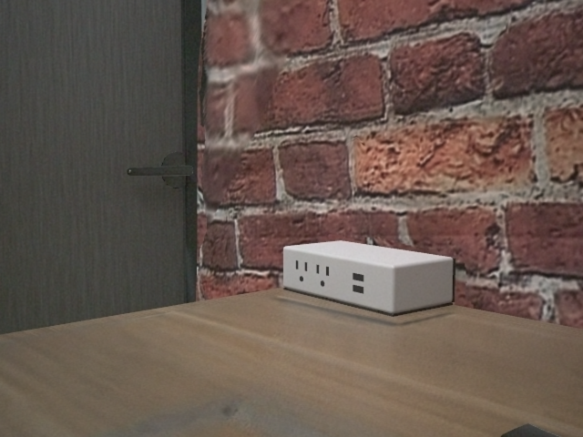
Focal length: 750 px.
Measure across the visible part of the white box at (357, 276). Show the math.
Actual span ~ 15.6 cm
Endpoints: (283, 265), (454, 291)
Span in pixels = sqrt((454 - 283)**2 + (291 - 265)**2) = 173 px
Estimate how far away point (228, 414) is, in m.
0.369
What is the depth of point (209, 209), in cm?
86.2
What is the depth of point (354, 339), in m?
0.515
